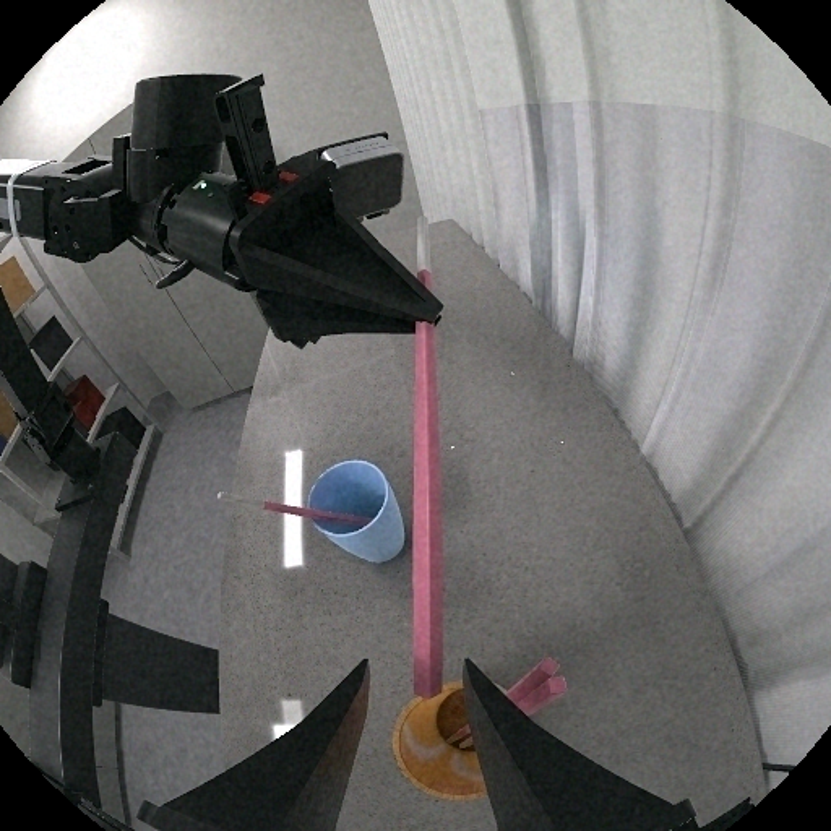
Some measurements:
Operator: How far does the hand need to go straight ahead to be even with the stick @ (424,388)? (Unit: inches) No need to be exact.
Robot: 2 inches.
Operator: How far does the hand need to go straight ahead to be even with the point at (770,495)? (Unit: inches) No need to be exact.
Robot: 4 inches.
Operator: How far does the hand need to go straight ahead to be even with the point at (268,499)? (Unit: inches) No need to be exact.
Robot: 13 inches.
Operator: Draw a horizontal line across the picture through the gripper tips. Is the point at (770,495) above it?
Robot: Yes.
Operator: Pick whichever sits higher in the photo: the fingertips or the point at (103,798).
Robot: The fingertips.
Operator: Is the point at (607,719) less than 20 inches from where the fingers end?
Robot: Yes.
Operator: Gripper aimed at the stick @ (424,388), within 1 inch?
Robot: No.
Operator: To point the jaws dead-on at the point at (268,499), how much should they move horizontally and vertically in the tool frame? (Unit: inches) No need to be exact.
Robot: Left: 8 inches and down: 4 inches.
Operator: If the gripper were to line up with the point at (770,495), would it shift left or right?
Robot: Right.
